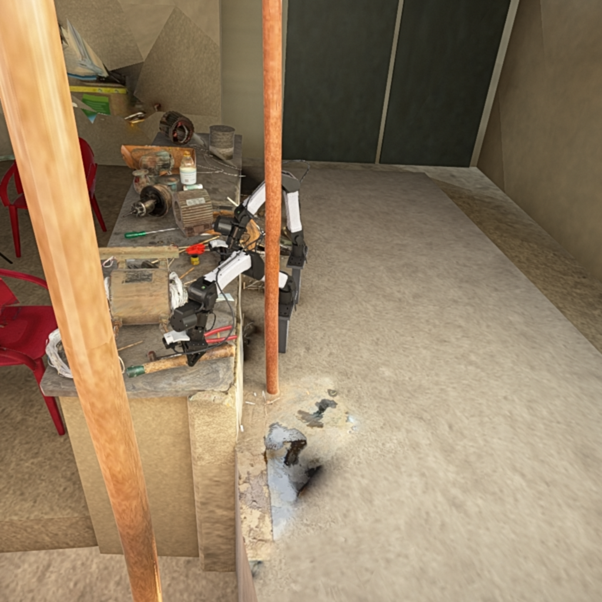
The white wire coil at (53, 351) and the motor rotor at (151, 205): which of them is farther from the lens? The motor rotor
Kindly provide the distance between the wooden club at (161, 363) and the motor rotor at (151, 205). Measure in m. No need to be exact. About 1.2 meters
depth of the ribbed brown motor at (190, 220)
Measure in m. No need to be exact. About 2.5 meters
